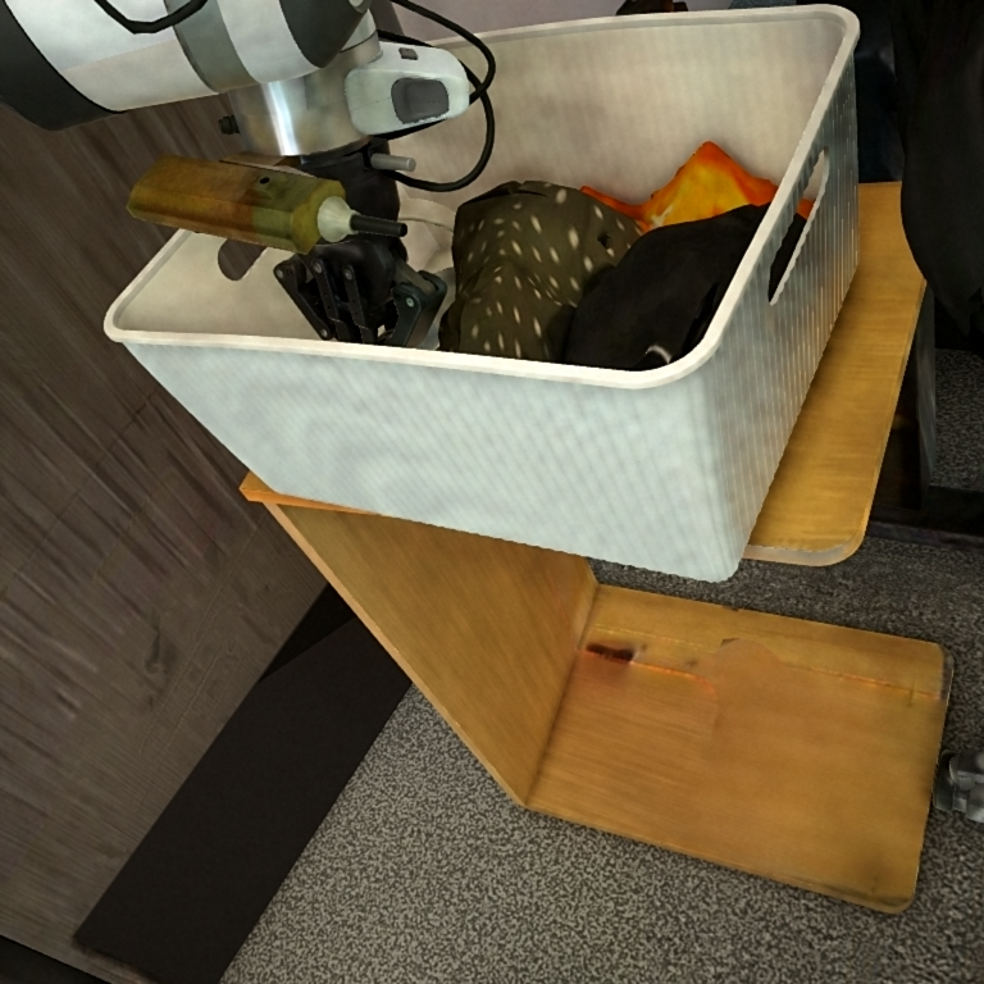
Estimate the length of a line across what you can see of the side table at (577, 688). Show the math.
Actual span ≈ 32.0 cm
Edge pixels: (545, 814), (604, 584)
Span in the image = √((604 - 545)² + (814 - 584)²) = 237 px
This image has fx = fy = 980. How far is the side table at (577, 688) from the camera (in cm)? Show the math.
Depth = focal length · actual span / span in the image = 980 · 32.0 / 237 = 132.3 cm
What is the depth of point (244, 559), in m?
1.053
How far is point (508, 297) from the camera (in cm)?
59.6
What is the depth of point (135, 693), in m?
0.976
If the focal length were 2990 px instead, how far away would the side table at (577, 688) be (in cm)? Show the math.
Depth = focal length · actual span / span in the image = 2990 · 32.0 / 237 = 403.7 cm
